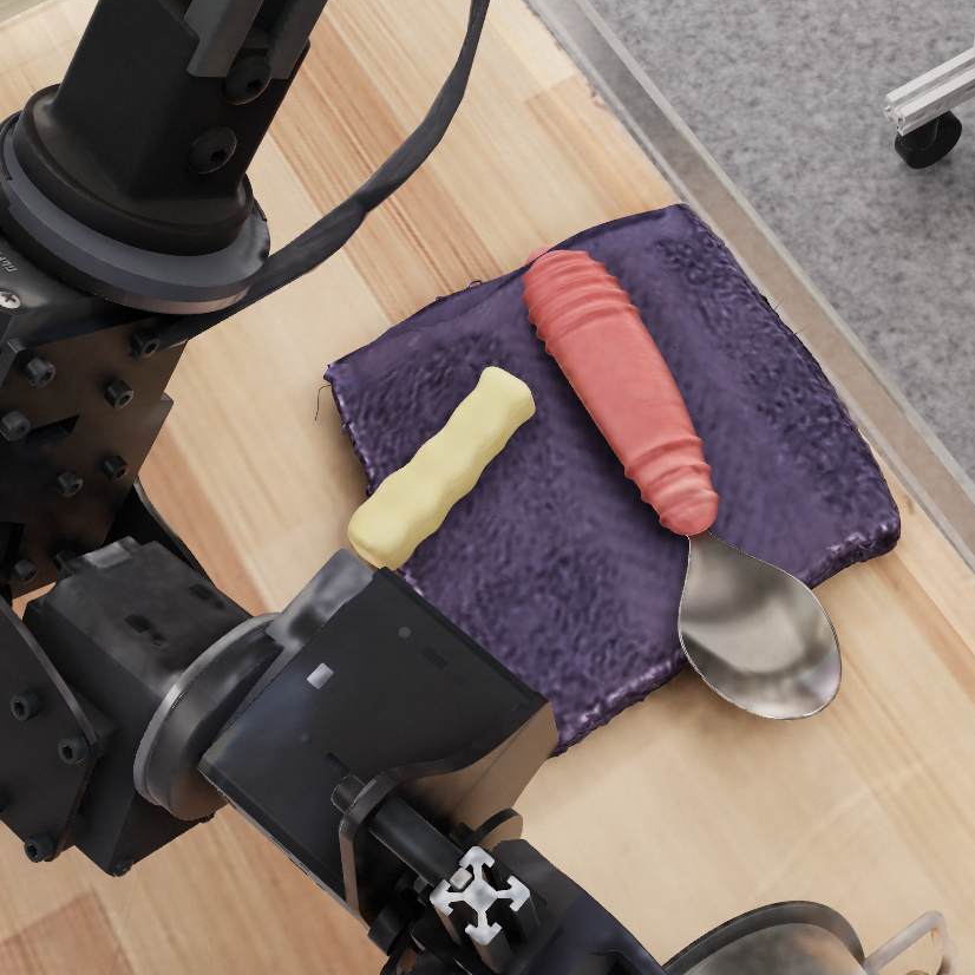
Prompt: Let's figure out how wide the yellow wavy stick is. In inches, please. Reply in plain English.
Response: About 0.6 inches across.

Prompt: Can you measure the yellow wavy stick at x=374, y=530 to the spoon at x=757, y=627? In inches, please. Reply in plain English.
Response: 3.4 inches or so.

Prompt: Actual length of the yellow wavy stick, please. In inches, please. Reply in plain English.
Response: Around 2.1 inches long.

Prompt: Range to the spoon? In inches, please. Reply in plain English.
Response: The depth is 16.4 inches.

